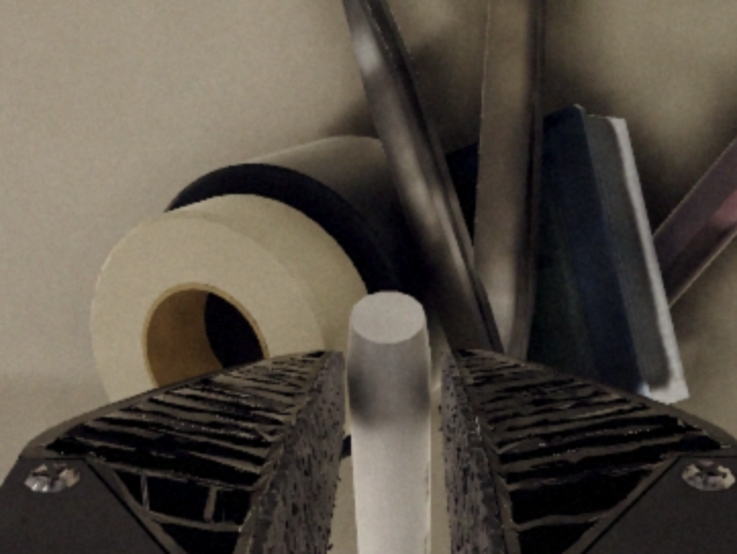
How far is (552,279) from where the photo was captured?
7.07 inches

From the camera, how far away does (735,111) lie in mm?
185

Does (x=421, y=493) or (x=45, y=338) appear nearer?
(x=421, y=493)

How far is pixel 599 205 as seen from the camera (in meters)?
0.174

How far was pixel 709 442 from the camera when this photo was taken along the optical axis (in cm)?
11.3

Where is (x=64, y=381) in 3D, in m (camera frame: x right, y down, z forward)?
(-0.072, 0.025, 0.272)

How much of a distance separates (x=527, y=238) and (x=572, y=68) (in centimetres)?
3.5

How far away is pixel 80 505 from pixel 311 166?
0.322 feet

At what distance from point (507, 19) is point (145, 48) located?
0.090 m

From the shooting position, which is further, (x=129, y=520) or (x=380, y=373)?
(x=380, y=373)

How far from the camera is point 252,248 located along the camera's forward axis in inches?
6.81

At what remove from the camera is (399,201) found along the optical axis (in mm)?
194

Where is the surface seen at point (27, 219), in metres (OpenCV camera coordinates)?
(-0.078, -0.013, 0.264)

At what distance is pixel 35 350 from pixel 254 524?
0.189 m

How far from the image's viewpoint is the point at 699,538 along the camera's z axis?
9.4 centimetres

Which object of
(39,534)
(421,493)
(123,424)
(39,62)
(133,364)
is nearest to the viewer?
(39,534)

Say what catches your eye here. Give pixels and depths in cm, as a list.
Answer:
- dark blue digital meter [615,274]: 17.2 cm
- white marker [386,395]: 15.0 cm

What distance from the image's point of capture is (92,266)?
25.8 cm
